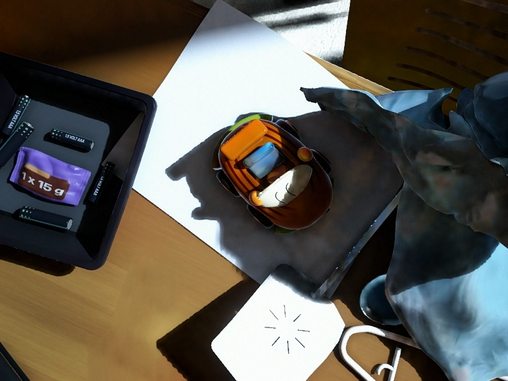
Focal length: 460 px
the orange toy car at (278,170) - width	7.8 centimeters
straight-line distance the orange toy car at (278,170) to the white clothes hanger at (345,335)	17.6 centimeters
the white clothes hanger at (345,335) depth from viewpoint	45.3 centimeters
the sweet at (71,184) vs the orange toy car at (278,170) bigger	the orange toy car
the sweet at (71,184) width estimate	4.2 centimeters
